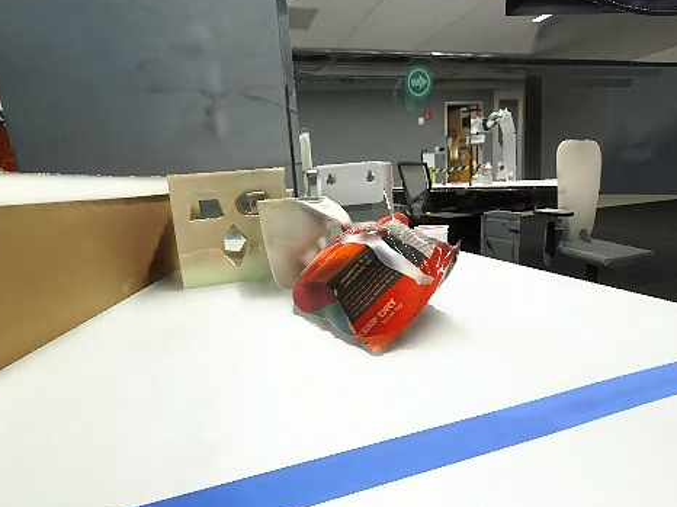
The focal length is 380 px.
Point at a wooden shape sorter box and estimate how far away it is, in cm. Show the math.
Location: (201, 257)
Endpoints: (225, 171), (236, 283)
Apparent span = √((236 - 225)² + (283 - 171)²) = 113 px
True span ≈ 14.2 cm
Distance = focal length · true span / apparent span = 380 · 14.2 / 113 = 47.8 cm
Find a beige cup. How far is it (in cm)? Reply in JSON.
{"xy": [289, 256], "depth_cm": 42.2}
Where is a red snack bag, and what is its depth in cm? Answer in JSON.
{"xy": [376, 273], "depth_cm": 30.1}
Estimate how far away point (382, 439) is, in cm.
17.6
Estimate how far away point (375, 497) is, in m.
0.14
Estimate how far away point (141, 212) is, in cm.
50.3
